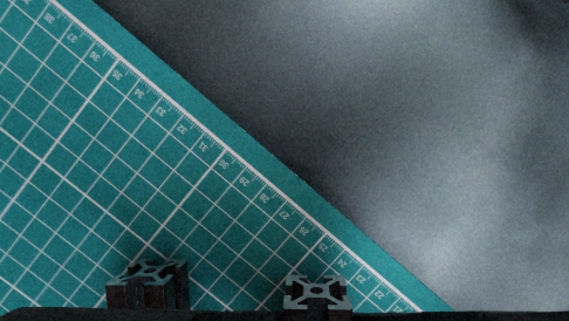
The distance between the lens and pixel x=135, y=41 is 11 cm.
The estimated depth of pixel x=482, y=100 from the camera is 11 cm.
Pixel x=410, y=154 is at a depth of 11 cm.
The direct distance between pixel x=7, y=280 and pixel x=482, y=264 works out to 19 cm.
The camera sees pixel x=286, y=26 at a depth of 11 cm.
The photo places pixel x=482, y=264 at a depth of 11 cm.
